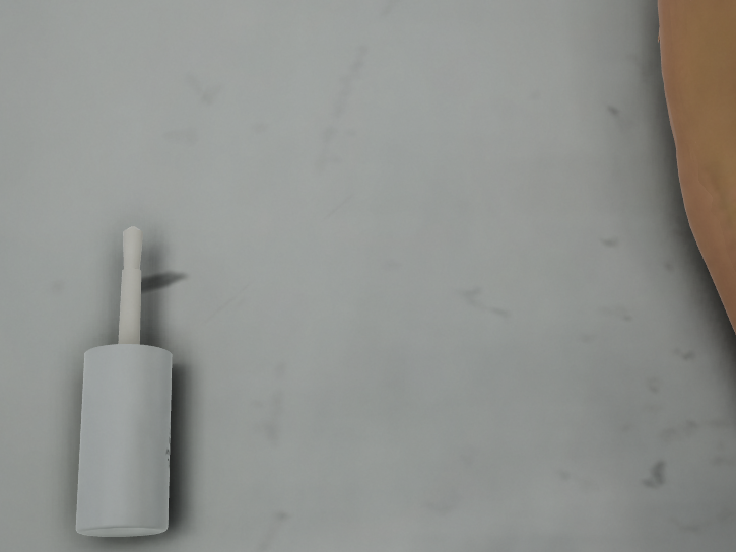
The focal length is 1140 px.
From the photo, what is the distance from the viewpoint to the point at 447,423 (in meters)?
0.21

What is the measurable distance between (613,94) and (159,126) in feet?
0.30

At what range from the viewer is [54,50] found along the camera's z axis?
24.1 cm

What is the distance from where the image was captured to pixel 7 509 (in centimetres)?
21.1

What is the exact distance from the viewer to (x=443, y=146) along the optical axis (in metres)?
0.23

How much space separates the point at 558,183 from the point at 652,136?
2.1cm

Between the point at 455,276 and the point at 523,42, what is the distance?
0.172 ft

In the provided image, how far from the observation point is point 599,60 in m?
0.23

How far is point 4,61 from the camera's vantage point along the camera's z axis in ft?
0.79

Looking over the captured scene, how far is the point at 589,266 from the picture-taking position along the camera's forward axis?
0.704 feet

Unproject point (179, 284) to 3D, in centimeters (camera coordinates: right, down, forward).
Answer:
(-3.6, 0.2, 22.1)

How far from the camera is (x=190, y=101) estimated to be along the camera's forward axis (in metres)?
0.23

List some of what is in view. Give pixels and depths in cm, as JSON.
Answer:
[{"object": "white nail polish cap", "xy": [113, 406], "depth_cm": 19.8}]

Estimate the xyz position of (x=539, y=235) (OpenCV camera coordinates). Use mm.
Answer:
(33, -8, 217)

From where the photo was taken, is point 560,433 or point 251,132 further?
point 251,132

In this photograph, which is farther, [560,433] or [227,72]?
[227,72]

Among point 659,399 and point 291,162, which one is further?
point 291,162

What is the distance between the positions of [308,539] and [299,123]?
82 millimetres
